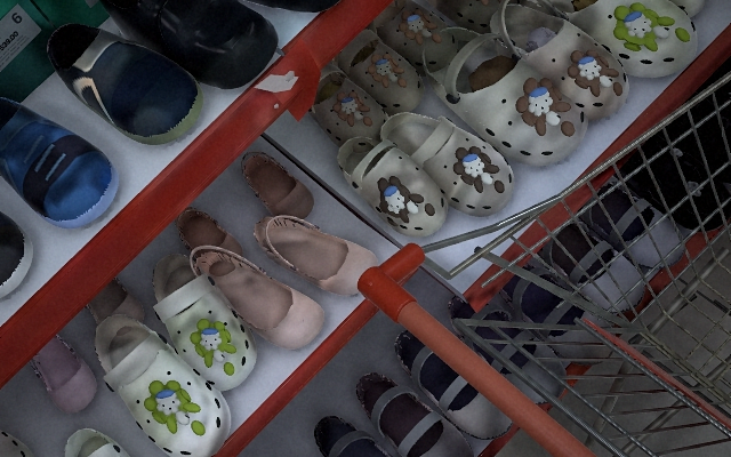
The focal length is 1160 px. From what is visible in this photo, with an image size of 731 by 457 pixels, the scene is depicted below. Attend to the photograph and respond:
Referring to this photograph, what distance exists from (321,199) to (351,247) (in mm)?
98

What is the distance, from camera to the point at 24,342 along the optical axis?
954mm

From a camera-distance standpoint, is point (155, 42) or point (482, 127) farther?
point (482, 127)

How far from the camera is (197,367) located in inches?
48.53

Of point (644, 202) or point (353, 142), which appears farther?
point (644, 202)

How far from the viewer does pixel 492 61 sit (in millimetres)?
1302

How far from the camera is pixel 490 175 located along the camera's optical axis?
1.251 m

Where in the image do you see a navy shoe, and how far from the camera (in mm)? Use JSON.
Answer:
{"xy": [111, 65], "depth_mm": 966}

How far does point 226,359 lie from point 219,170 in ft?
0.995

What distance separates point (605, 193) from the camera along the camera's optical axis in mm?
1196

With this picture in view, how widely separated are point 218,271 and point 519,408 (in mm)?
490

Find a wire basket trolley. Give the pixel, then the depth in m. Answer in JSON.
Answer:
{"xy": [412, 314], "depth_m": 0.998}

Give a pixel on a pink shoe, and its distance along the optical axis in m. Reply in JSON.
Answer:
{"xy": [72, 378], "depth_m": 1.294}

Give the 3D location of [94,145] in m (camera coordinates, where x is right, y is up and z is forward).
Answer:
(-0.231, 0.071, 0.986)

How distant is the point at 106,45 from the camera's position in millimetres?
973

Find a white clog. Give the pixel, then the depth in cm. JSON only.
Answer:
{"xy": [536, 35], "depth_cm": 127.7}

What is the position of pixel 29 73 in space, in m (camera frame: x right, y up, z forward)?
(-0.303, 0.139, 1.042)

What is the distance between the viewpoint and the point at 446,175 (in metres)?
1.258

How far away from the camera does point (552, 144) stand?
1.246 metres

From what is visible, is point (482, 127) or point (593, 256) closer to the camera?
point (482, 127)

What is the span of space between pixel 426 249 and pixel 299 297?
0.226m
